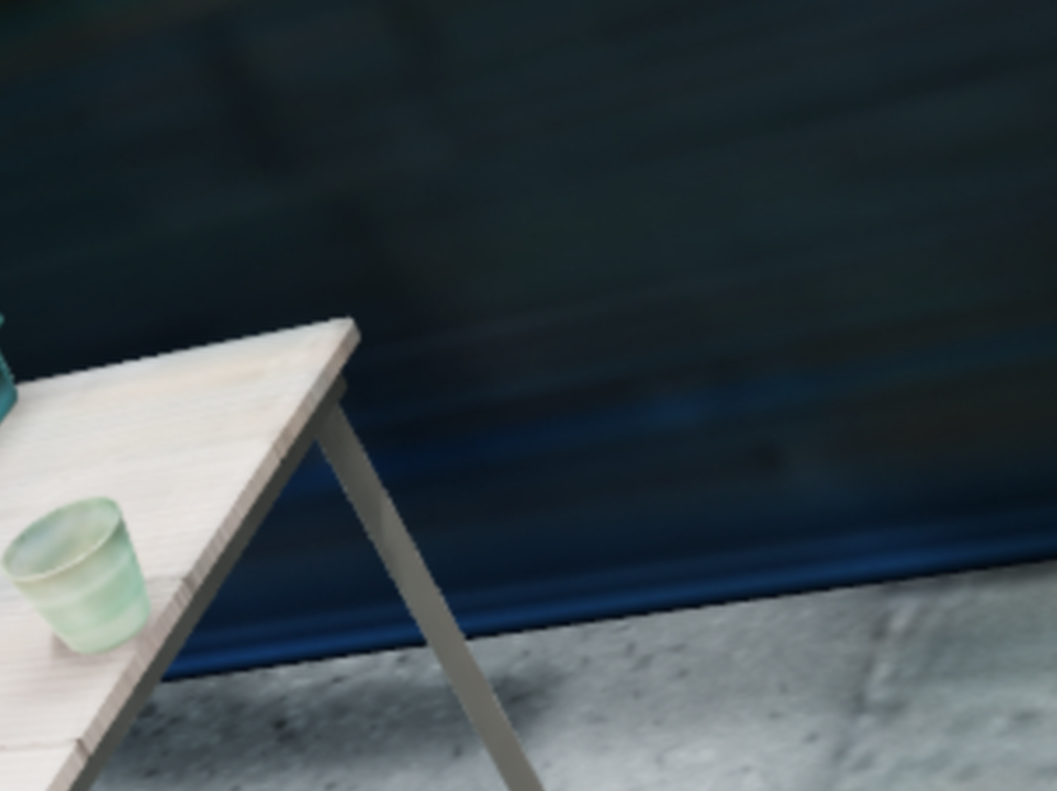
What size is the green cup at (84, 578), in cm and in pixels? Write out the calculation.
Real size ≈ 7.0 cm
Endpoints: (25, 598), (139, 560)
Size in pixels = √((139 - 25)² + (598 - 560)²) = 120 px
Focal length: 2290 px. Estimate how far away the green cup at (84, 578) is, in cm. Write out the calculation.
Depth = focal length × real size / size in pixels = 2290 × 7.0 / 120 = 133.6 cm
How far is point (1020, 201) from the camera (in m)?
1.589
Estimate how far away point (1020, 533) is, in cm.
175.5
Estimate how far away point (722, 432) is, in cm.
180.0
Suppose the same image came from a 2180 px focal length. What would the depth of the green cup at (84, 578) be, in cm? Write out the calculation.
Depth = focal length × real size / size in pixels = 2180 × 7.0 / 120 = 127.2 cm
